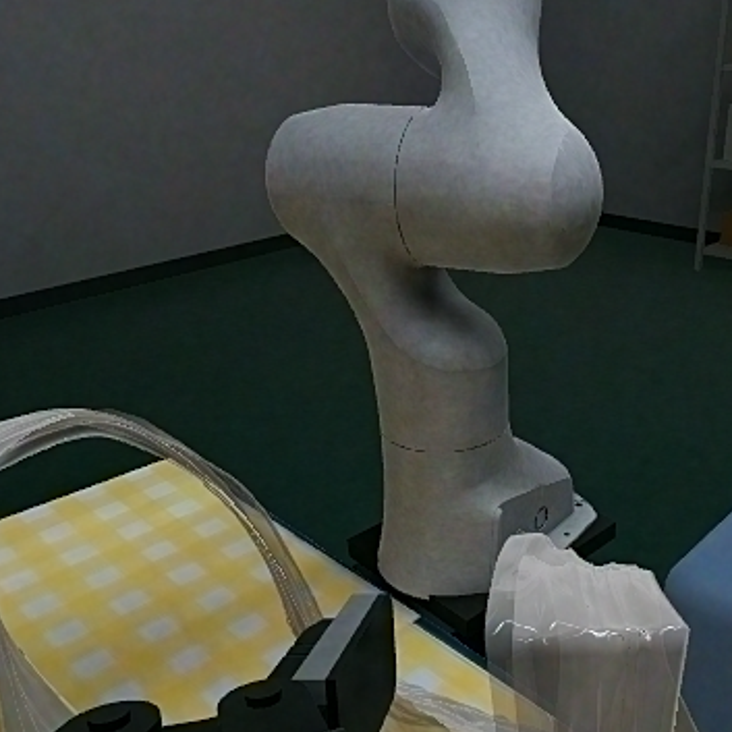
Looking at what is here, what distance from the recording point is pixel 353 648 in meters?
0.123

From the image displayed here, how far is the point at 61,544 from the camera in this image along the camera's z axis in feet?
2.780

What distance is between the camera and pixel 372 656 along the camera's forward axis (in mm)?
133

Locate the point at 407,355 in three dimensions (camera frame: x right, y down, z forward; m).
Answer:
(0.036, -0.005, 0.605)

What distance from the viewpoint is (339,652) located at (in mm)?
122

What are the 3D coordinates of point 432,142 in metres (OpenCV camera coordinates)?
(0.050, -0.145, 0.549)

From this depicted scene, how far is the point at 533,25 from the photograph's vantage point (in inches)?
23.15

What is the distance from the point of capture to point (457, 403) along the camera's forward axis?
24.09 inches

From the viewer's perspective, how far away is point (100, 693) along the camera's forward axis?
2.104 feet

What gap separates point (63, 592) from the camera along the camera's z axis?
2.533ft

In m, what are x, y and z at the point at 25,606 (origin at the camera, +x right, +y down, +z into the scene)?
(-0.292, 0.221, 0.759)

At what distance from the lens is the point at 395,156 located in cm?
56.0
